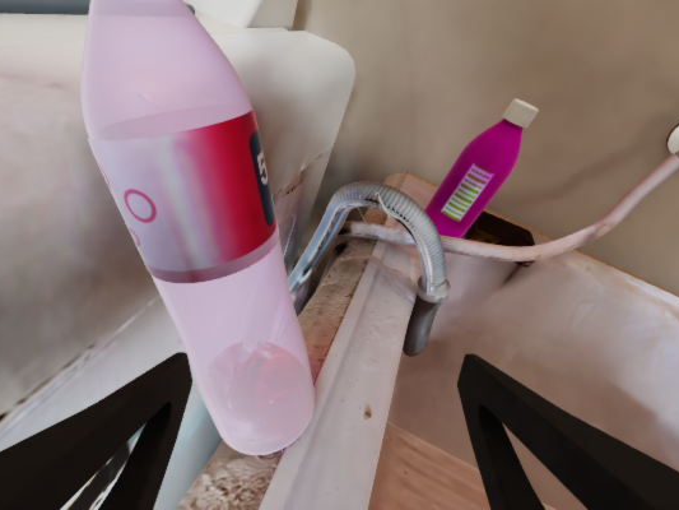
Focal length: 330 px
camera to the pale pink hose located at column 502, row 254 distance pls
Answer in m. Tell me briefly.
Close to 0.399 m.
Need depth of the grey ribbed drain hose located at column 366, row 196 from the camera. Answer in m. Answer in a sentence.
The camera is 0.308 m from the grey ribbed drain hose located at column 366, row 196.
At what distance from the camera does the magenta bottle located at column 486, row 176 appear (m)? Answer in a sentence.
It's 0.406 m away.
Point column 390, row 272 is how far from the pink plastic bottle located at column 226, row 246 (m)? Answer in a sentence.
I'd say 0.269 m.
Compare the depth of point column 637, row 466 and point column 446, row 432; which is closer to the camera? Answer in a sentence.
It's point column 637, row 466.
Report the depth value at the pink plastic bottle located at column 226, row 246. Answer in m. Tell me briefly.
0.125 m from the camera.
Distance from camera: which is greater, point column 435, row 233 or point column 52, row 160? Answer in a sentence.
Point column 435, row 233 is the more distant one.
Point column 649, row 357 is how far from the camera (m)? Tell me briefly.
Looks like 0.529 m.
